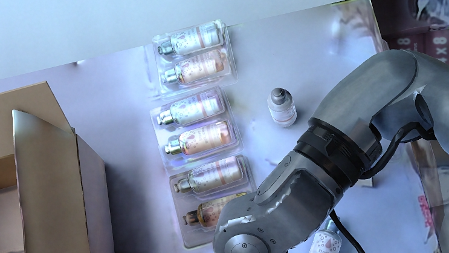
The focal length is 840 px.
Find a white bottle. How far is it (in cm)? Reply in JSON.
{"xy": [187, 38], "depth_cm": 101.3}
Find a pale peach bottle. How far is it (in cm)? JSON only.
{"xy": [198, 138], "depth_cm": 95.8}
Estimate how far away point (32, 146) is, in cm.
87.3
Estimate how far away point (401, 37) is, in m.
1.50
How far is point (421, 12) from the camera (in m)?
1.49
